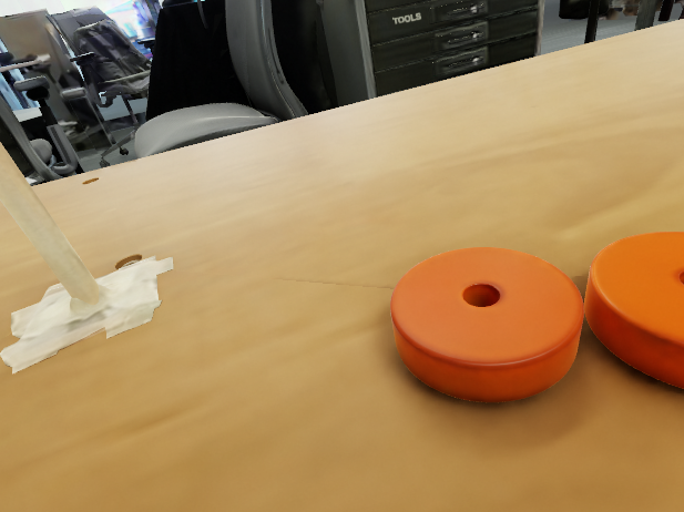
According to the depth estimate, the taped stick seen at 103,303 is 0.120 m from the camera.
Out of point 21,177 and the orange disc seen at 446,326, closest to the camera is the orange disc seen at 446,326.
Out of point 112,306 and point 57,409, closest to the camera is point 57,409.
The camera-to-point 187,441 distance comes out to 0.075 m.
